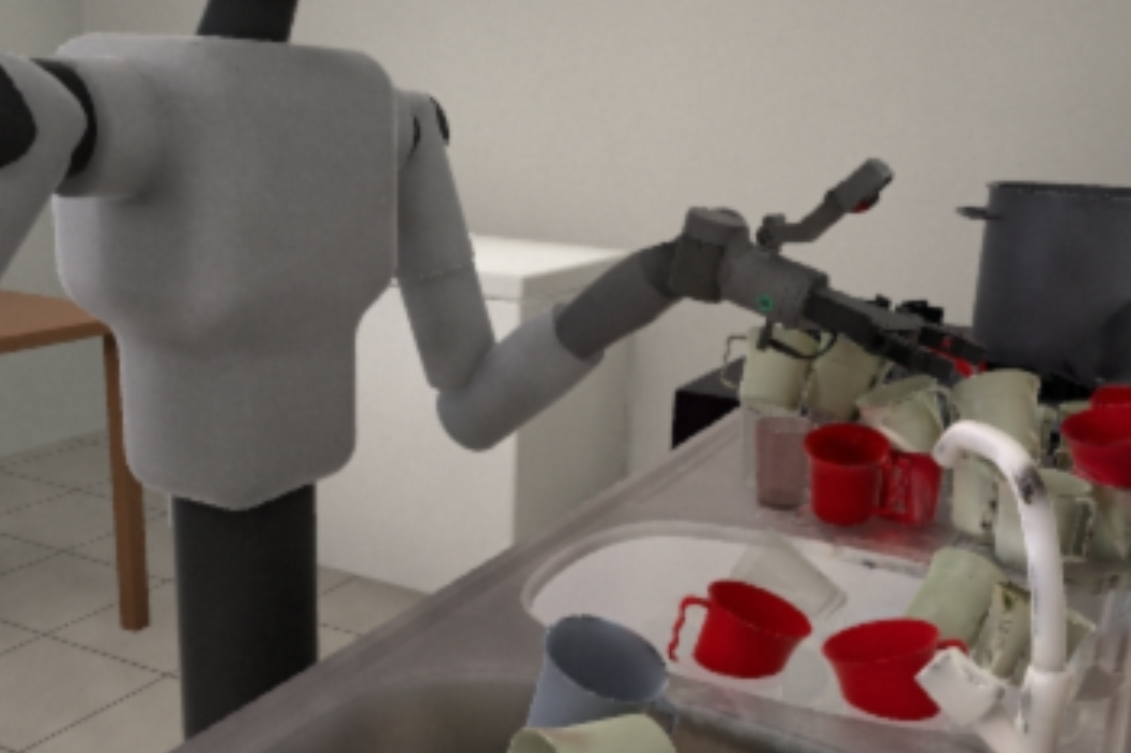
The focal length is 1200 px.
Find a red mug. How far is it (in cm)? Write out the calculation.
Location: (835, 457)
Edge pixels: (849, 423), (859, 523)
Apparent size = √((859 - 849)² + (523 - 423)²) = 100 px
Physical size ≈ 11.0 cm
Depth = focal length · physical size / apparent size = 1200 · 11.0 / 100 = 132.0 cm
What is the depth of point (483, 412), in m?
1.26
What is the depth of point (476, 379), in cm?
126.2
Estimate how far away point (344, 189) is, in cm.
101.7
